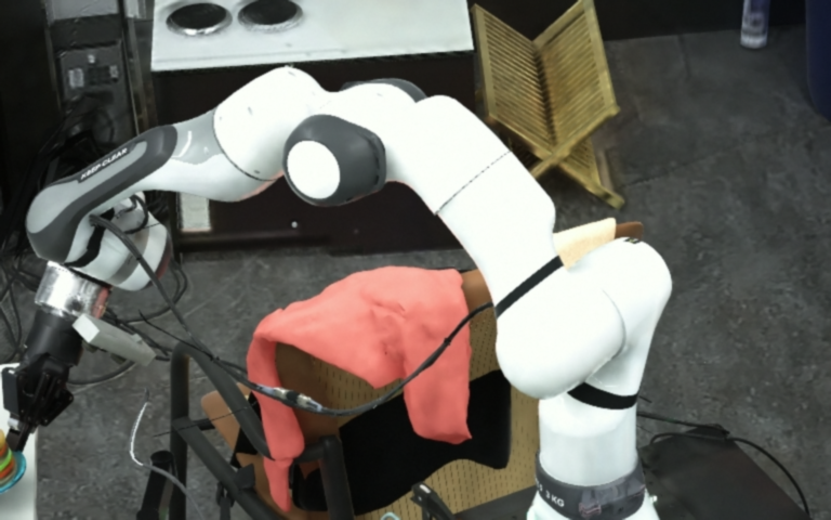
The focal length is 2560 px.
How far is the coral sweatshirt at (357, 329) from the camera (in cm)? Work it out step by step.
Real span: about 13.3 cm
Edges: (357, 272), (357, 375)
Apparent span = 375 - 272 = 103 px
Depth = focal length * real span / apparent span = 2560 * 13.3 / 103 = 330.6 cm
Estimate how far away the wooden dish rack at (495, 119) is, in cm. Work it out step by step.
Real span: about 25.6 cm
Edges: (484, 110), (615, 102)
Apparent span = sqrt((615 - 484)^2 + (110 - 102)^2) = 131 px
Depth = focal length * real span / apparent span = 2560 * 25.6 / 131 = 500.3 cm
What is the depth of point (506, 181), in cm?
280.3
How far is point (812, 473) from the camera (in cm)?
439.3
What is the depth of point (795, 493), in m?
4.35
